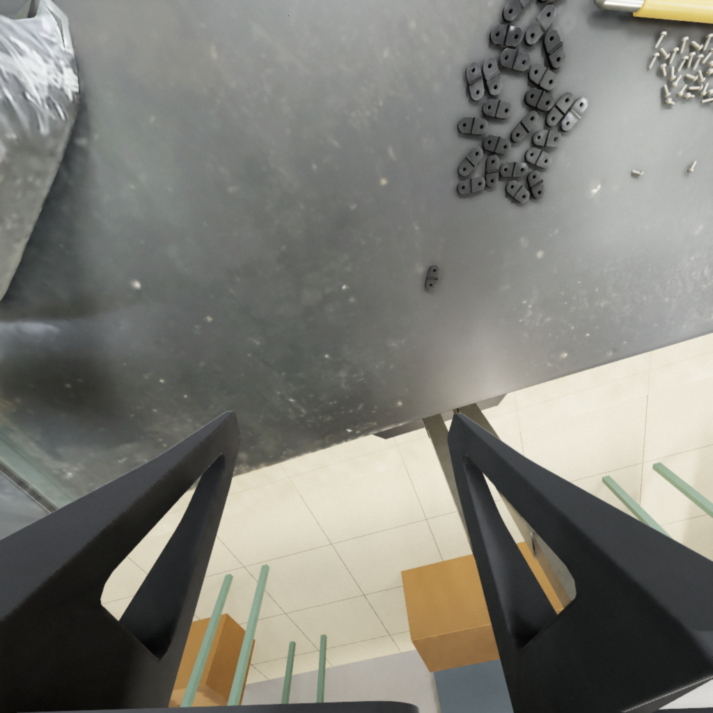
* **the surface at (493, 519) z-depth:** 92 millimetres
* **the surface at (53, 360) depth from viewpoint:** 297 millimetres
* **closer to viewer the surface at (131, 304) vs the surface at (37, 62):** the surface at (37, 62)
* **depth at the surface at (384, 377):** 315 millimetres
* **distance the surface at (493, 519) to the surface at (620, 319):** 311 millimetres
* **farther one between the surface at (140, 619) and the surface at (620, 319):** the surface at (620, 319)
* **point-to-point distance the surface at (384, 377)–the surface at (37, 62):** 343 millimetres
